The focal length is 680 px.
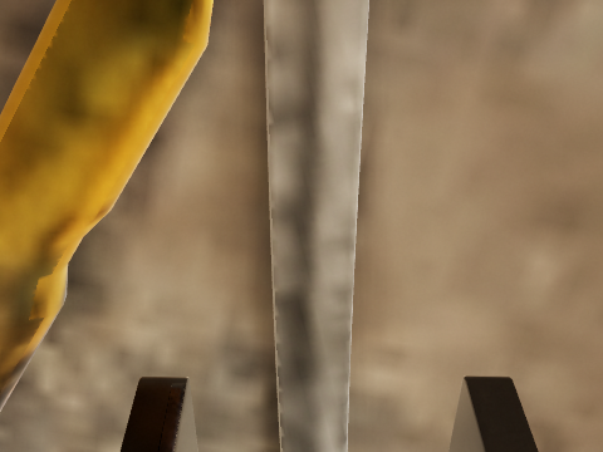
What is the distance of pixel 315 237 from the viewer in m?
0.105

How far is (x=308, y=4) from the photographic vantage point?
0.091 metres

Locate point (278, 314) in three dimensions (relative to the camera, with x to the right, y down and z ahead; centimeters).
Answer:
(-0.4, 1.4, 11.1)

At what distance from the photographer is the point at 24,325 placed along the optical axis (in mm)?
98

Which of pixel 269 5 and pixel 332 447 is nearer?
pixel 269 5

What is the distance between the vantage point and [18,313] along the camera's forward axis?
9.7cm

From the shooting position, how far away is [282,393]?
117 millimetres

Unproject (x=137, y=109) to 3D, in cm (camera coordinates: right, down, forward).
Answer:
(-2.1, -1.5, 8.7)

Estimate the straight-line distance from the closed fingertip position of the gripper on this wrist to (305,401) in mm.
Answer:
13

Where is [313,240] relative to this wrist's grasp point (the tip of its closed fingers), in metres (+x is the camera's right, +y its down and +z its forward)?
(-0.002, -0.026, 0.001)

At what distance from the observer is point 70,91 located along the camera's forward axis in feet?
0.274

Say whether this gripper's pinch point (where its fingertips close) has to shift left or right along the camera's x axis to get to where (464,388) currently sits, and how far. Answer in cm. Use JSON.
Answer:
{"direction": "right", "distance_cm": 1.9}

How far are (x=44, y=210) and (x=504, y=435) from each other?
6.7 cm

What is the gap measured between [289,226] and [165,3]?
3.8 centimetres

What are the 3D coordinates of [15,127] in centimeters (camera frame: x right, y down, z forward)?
(-3.6, -1.3, 8.7)

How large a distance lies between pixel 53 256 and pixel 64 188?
0.013 meters

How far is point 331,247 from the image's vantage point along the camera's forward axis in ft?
0.347

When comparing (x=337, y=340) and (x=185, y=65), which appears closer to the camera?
(x=185, y=65)

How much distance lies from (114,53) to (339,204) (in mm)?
39

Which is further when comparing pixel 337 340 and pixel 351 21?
pixel 337 340

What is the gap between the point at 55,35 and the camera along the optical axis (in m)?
0.083

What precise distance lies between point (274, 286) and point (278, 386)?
1.9cm

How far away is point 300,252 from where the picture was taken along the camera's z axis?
0.348ft
